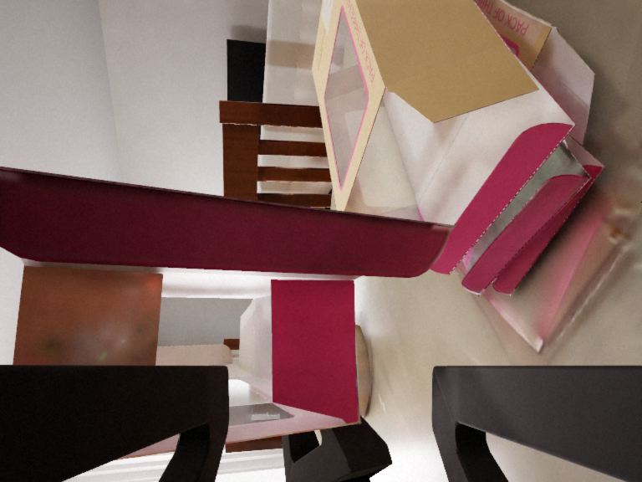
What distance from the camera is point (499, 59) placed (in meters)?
0.138

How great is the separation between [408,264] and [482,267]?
129 millimetres

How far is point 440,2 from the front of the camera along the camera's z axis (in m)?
0.169

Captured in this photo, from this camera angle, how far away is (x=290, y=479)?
0.575ft

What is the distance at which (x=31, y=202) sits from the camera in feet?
0.186

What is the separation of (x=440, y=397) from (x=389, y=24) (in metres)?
0.161

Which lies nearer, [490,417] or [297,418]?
[490,417]

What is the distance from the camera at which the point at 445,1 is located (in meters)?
0.168

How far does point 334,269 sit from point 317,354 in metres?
0.045

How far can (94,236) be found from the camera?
0.062m

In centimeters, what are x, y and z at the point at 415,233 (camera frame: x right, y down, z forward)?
(2.2, -0.2, 8.8)

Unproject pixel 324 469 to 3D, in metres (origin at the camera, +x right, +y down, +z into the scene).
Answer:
(0.001, 0.089, 0.147)

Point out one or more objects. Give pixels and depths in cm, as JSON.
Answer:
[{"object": "open box", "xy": [98, 253], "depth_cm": 6.3}]

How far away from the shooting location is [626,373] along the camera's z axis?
0.033 m

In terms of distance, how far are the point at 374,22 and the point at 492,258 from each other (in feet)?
0.424

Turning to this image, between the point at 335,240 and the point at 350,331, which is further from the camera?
the point at 350,331

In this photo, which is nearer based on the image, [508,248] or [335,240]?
[335,240]

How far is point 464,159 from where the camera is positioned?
16.9 cm
